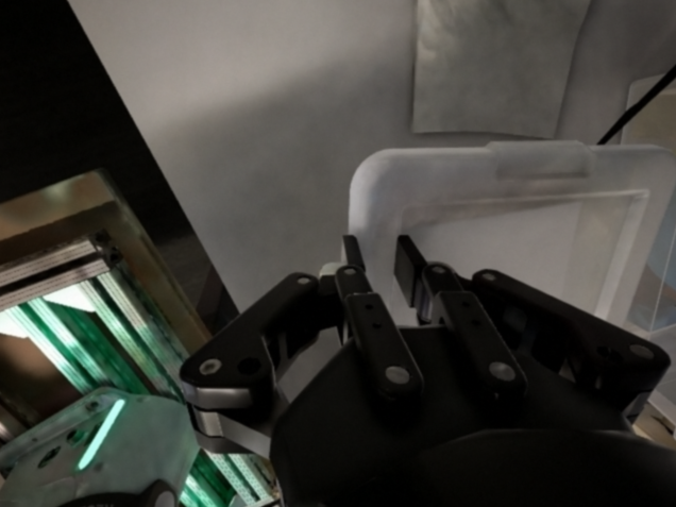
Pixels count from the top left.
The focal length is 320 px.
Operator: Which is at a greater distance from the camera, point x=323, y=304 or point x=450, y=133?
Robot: Point x=450, y=133
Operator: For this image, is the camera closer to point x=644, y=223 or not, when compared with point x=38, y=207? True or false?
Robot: True
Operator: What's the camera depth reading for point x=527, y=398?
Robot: 78 millimetres
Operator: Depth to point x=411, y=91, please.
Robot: 243 millimetres
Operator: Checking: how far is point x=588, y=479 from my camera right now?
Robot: 36 millimetres
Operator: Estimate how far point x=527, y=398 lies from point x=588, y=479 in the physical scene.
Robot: 46 millimetres
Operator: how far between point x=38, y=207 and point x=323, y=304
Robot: 379 millimetres
